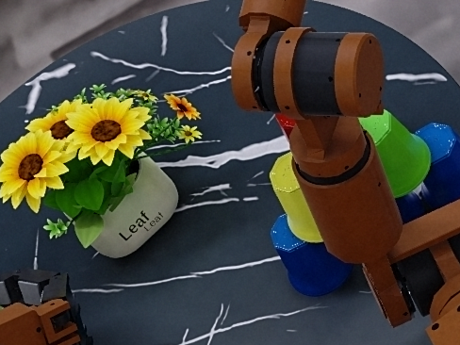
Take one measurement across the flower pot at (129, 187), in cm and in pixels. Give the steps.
Real size: about 17.9 cm
Edge pixels: (23, 136), (176, 187)
Size in pixels = sqrt((176 - 23)^2 + (187 - 136)^2) = 161 px
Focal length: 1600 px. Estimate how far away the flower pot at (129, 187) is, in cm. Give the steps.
Distance from the camera = focal length * real size / size in pixels = 1600 * 17.9 / 161 = 177.9 cm
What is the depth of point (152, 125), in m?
1.724
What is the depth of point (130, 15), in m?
2.997
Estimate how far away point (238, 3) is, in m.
1.895
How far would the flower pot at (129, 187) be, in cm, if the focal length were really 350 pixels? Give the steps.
Distance from the camera = focal length * real size / size in pixels = 350 * 17.9 / 161 = 38.9 cm
